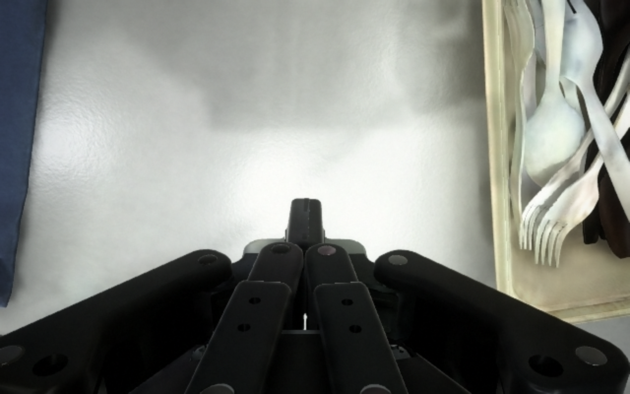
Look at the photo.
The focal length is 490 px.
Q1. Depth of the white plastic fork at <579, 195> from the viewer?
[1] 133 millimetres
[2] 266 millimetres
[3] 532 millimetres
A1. 2

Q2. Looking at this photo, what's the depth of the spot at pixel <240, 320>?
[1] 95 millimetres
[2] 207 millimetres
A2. 1

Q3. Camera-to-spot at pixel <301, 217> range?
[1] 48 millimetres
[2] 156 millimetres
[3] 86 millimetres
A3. 2

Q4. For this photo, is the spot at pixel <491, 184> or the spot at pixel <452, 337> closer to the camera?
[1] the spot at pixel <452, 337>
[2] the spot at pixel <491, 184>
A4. 1

